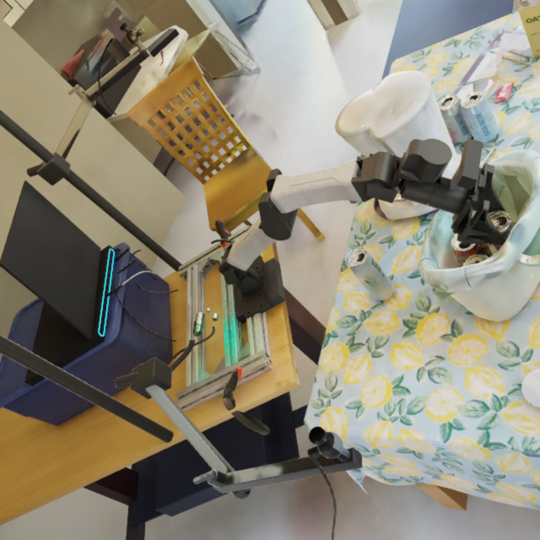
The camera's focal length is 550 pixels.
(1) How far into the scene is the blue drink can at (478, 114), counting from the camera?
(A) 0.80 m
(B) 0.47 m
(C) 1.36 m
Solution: (C)
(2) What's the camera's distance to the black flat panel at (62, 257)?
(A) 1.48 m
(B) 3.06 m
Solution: (A)
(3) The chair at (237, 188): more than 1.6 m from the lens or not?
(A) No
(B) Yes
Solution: (B)
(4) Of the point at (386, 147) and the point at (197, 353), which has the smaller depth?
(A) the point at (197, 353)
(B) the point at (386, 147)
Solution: (B)
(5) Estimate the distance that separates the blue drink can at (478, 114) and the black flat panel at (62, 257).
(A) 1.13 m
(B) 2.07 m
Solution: (A)
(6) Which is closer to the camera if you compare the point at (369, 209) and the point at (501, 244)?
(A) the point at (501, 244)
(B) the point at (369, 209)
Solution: (A)
